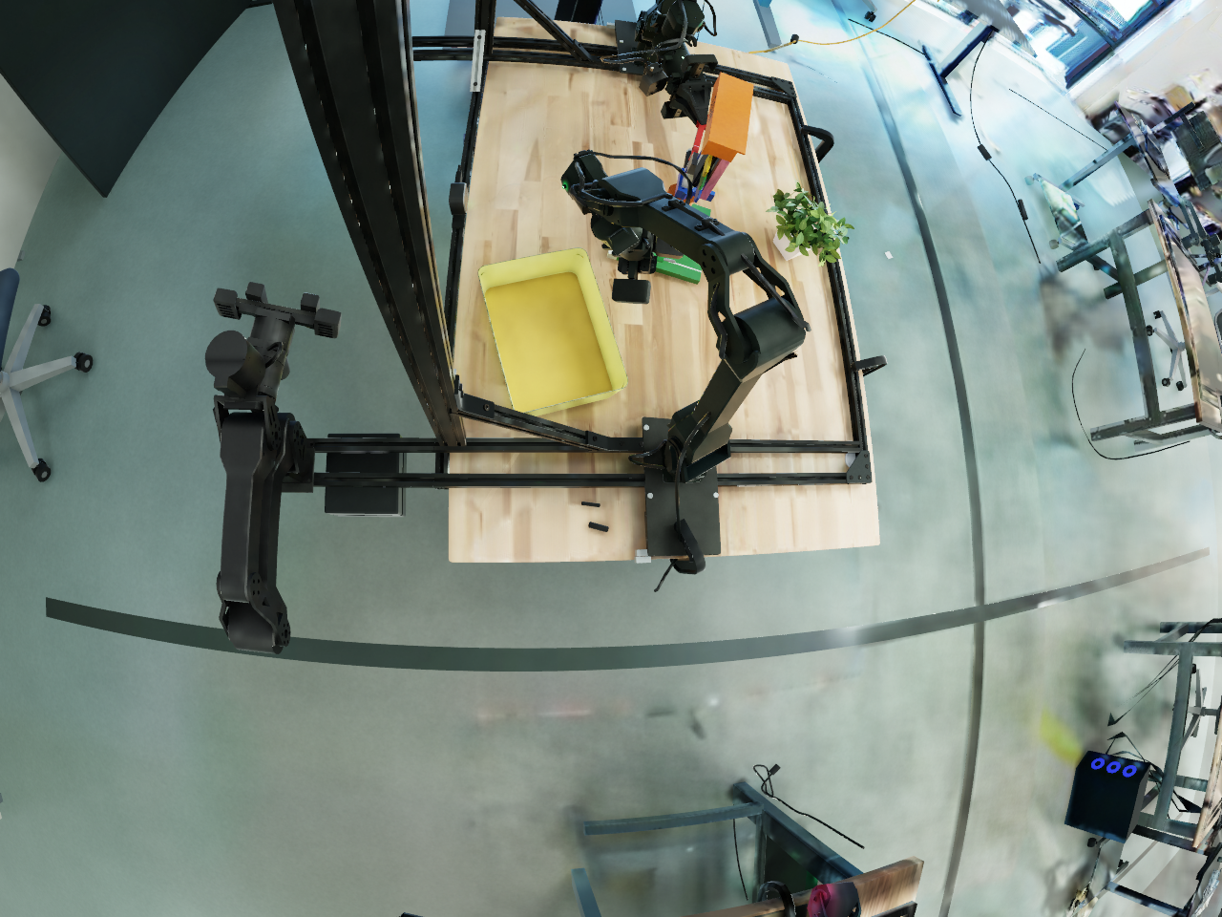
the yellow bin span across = 19 centimeters
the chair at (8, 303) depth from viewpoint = 89 centimeters
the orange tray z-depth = 62 centimeters
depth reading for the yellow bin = 87 centimeters
